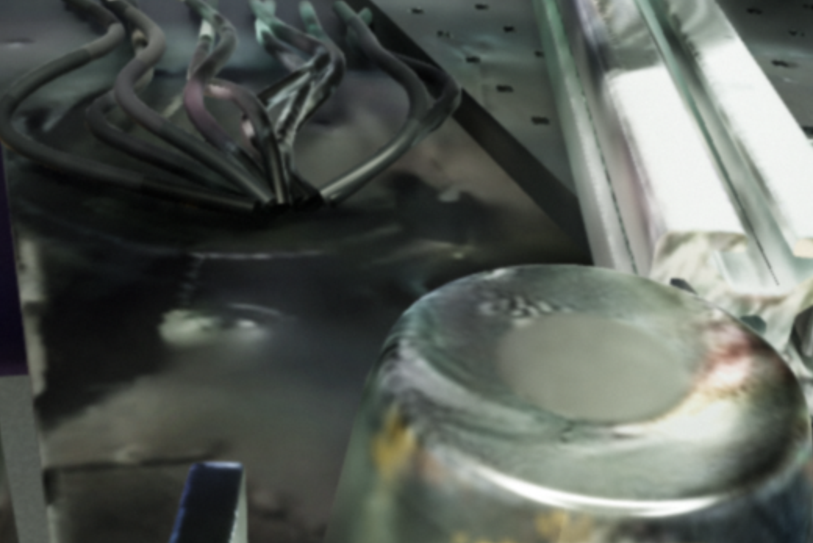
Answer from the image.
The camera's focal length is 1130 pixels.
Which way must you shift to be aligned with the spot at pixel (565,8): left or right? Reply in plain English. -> To grasp the spot at pixel (565,8), the jaws have to slide right.
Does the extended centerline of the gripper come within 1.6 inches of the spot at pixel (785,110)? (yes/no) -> No
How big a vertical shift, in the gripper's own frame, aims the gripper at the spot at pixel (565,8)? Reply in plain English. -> For the arm to point straight at the spot at pixel (565,8), its up/down shift in the gripper's own frame is 2.3 inches up.
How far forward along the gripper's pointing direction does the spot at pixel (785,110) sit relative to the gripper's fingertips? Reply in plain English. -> The approach-axis offset between the TCP and the spot at pixel (785,110) is 3.7 inches.
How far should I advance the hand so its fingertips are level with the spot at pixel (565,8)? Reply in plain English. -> Moving straight along its axis, the tool tip reaches the level of the spot at pixel (565,8) after 7.5 inches.
